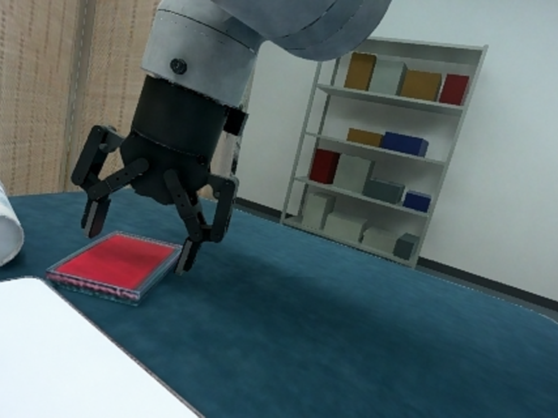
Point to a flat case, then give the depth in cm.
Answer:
(122, 269), 32.2 cm

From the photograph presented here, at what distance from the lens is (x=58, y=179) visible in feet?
3.028

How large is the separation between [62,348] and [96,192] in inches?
5.85

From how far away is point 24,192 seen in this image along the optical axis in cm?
75.2

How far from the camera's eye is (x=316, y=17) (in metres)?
0.215

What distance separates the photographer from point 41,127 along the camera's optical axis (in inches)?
30.62

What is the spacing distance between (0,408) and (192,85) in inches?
8.91

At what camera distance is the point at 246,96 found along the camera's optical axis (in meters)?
0.684

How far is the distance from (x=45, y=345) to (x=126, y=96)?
740 millimetres

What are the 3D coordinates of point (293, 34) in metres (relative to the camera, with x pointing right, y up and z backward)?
(0.008, 0.109, -0.229)

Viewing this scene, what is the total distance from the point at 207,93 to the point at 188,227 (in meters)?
0.119

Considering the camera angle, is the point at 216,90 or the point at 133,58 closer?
the point at 216,90

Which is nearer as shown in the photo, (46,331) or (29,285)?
(46,331)

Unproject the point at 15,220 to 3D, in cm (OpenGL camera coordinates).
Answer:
(-22.0, -0.9, -29.3)

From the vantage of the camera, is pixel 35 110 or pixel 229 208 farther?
pixel 35 110

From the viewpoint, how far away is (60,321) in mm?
243

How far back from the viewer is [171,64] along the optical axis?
0.850 feet

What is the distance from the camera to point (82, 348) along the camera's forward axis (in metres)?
0.224
